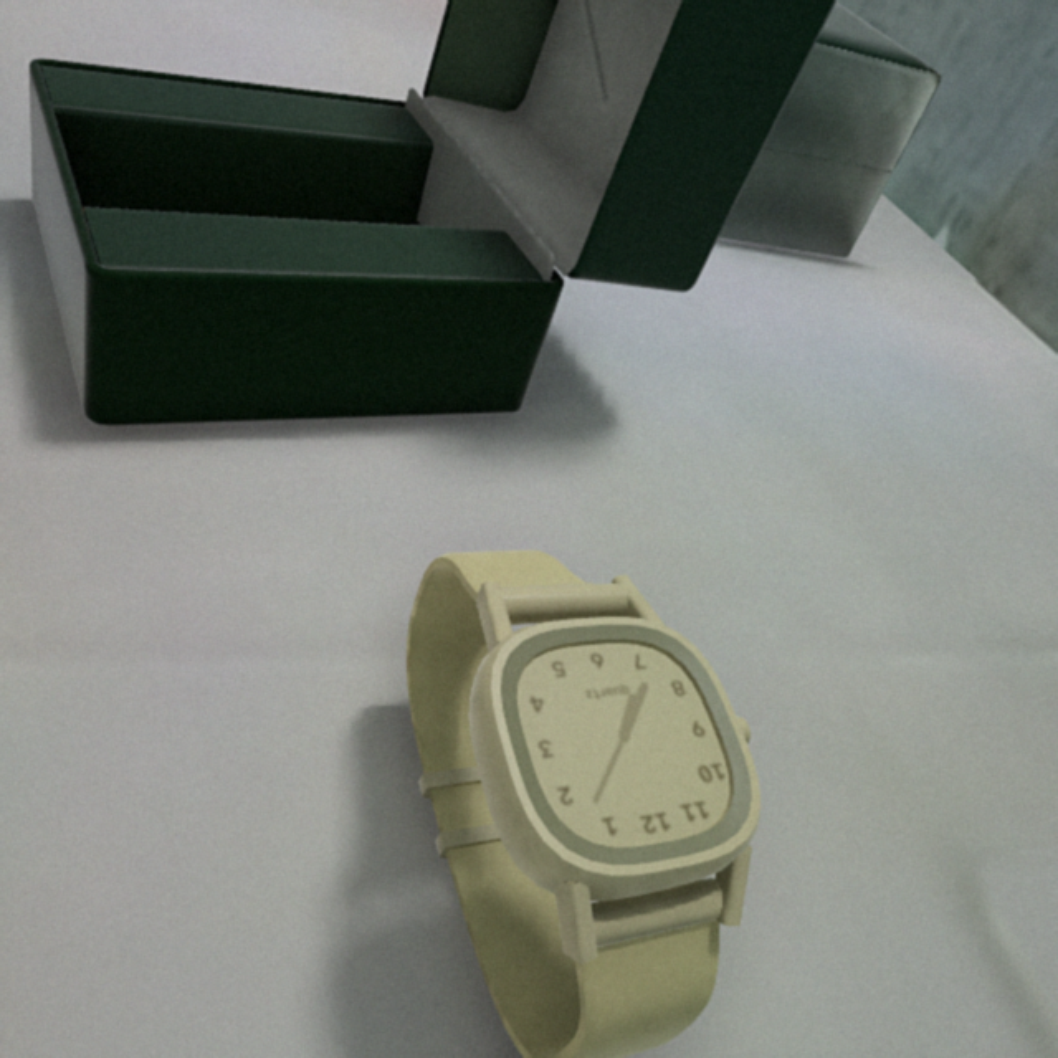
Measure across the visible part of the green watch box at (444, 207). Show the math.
Actual size ~ 15.6 cm
Endpoints: (38, 220), (736, 198)
Apparent size = sqrt((736 - 38)**2 + (220 - 198)**2) = 698 px
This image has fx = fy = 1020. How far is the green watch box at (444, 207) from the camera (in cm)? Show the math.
Distance = focal length * actual size / apparent size = 1020 * 15.6 / 698 = 22.8 cm
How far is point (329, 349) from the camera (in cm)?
22.0
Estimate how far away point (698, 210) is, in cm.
23.7
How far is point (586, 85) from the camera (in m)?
0.284
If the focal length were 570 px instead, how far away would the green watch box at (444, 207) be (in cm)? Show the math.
Distance = focal length * actual size / apparent size = 570 * 15.6 / 698 = 12.7 cm
